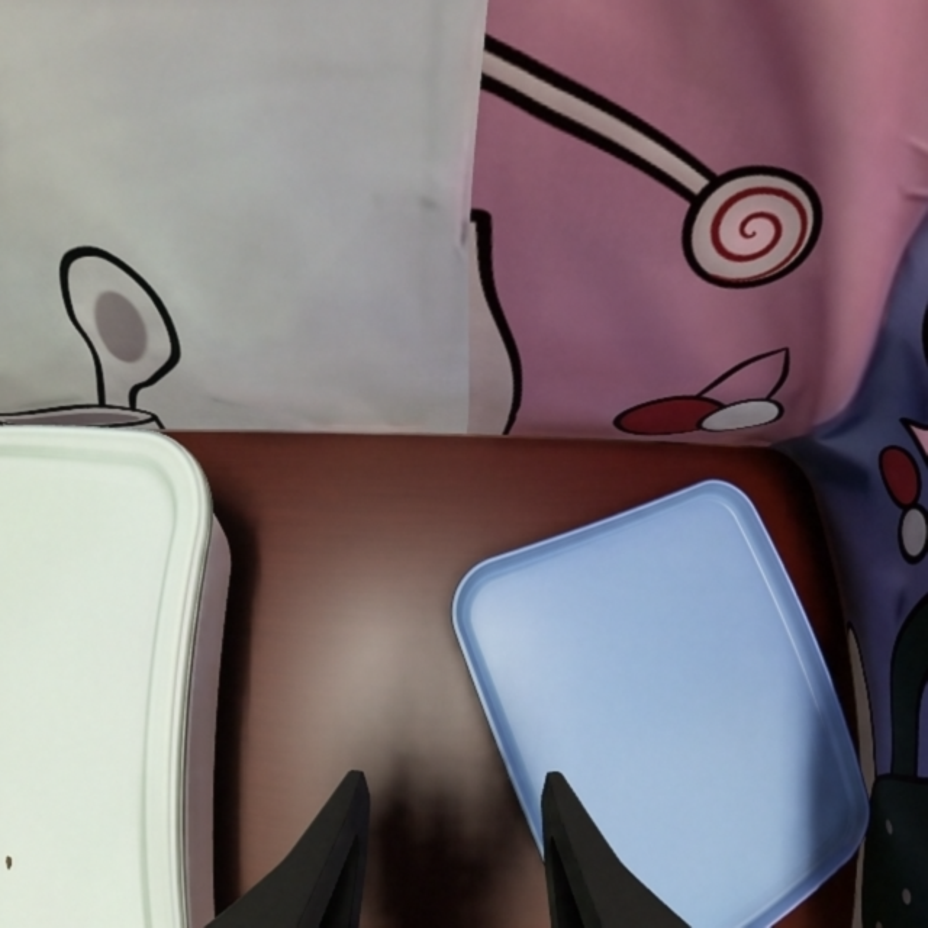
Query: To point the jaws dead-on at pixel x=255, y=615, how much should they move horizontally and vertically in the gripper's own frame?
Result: Left 119 millimetres, down 66 millimetres.
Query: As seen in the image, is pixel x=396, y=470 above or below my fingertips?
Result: Above.
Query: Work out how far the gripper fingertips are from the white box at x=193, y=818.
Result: 163 millimetres.
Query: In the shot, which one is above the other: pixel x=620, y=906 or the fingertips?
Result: The fingertips.
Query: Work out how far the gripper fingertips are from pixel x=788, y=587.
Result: 280 millimetres.
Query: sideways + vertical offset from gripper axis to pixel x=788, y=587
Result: Right 221 millimetres, down 67 millimetres.
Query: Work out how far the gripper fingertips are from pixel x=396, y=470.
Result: 224 millimetres.
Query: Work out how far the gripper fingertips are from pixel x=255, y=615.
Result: 198 millimetres.
